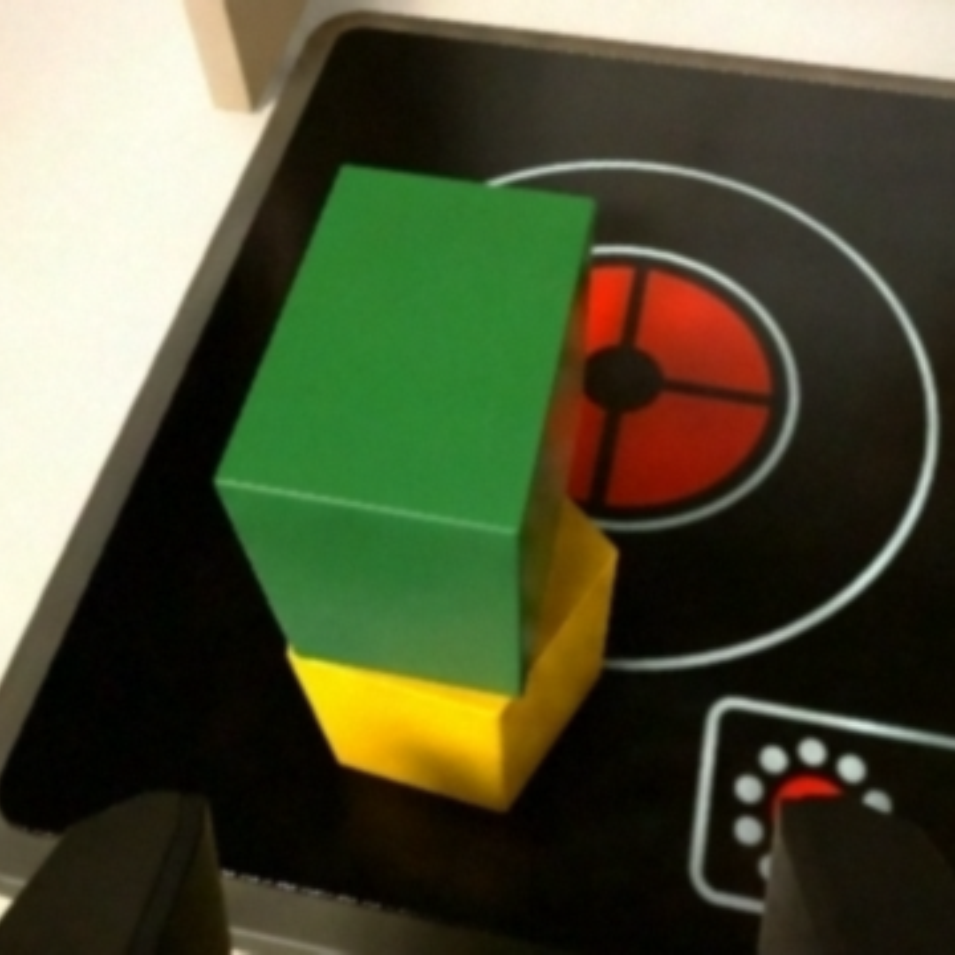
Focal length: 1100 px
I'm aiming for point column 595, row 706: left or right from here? Pretty sure it's right.
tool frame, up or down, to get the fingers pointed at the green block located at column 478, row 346 Shift up.
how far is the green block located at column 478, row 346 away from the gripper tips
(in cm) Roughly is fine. I estimate 5cm.
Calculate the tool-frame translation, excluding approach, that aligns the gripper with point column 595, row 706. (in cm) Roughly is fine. Go 1cm right and 2cm down.
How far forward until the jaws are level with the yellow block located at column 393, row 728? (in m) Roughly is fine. About 0.03m, forward only.
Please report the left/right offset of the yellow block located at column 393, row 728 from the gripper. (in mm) I'd say 13mm left.
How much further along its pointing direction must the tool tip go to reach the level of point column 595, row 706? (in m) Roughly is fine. Around 0.05m to go.
